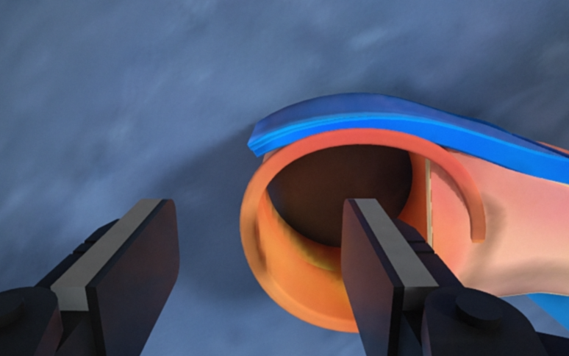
is the spot at (97, 59) further away than 23 centimeters from cam
Answer: no
Is the spot at (540, 89) in excess of 7 centimeters from the lens?
Answer: yes
Which of these two is further from the camera: the spot at (226, 11), the spot at (568, 281)? Use a full sentence.
Answer: In this photo, of the spot at (226, 11) and the spot at (568, 281), the more distant one is the spot at (226, 11).
From where this photo was taken, how far away is the spot at (509, 95)? Use a full sentence.
Answer: From the look of it, the spot at (509, 95) is 15.7 centimeters from the camera.
Depth estimate for the spot at (299, 191), please. Use a full sentence.
Answer: The spot at (299, 191) sits 16.8 centimeters from the camera.
From the viewpoint of this shot, is the spot at (523, 154) under 23 centimeters away?
Answer: yes
